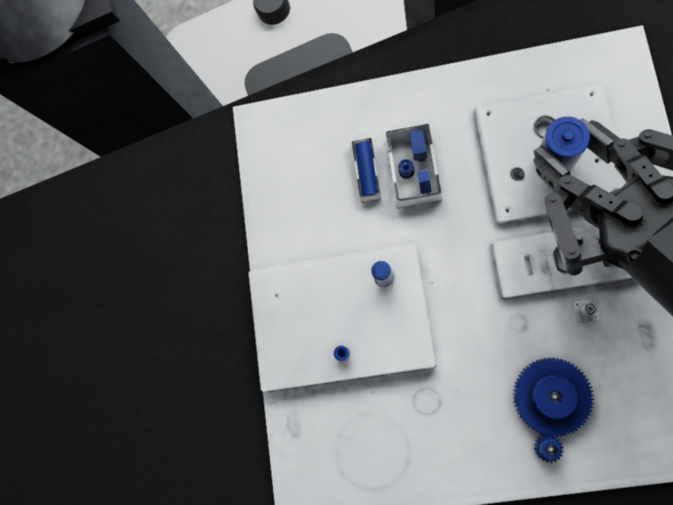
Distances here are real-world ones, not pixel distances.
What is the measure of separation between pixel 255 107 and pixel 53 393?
0.328 metres

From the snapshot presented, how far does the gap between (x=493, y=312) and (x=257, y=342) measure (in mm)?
204

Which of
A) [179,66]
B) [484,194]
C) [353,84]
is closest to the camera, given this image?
[484,194]

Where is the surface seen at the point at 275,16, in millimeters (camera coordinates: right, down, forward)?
(-119, -461, 1212)

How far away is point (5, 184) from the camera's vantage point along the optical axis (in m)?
1.534

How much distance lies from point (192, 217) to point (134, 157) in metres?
0.090

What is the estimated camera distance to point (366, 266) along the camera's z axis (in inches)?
21.03

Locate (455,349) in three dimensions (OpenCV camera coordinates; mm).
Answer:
(101, 83, 522)

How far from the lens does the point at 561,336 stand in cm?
50.9

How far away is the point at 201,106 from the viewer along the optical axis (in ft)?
3.109

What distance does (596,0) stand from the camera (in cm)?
56.4

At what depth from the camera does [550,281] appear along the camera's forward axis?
1.675 ft

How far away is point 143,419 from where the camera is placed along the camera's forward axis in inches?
22.18

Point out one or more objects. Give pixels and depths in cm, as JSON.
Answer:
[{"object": "small blue gear", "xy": [546, 457], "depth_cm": 47.4}, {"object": "large blue gear", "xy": [546, 372], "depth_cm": 49.6}, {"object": "large blue cylinder", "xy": [557, 139], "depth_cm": 47.4}, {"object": "thin blue rod", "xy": [365, 182], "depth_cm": 54.8}]

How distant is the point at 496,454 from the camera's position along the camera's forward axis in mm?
500

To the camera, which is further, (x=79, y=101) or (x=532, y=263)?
(x=79, y=101)

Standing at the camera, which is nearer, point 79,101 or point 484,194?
point 484,194

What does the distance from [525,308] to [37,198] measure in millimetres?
481
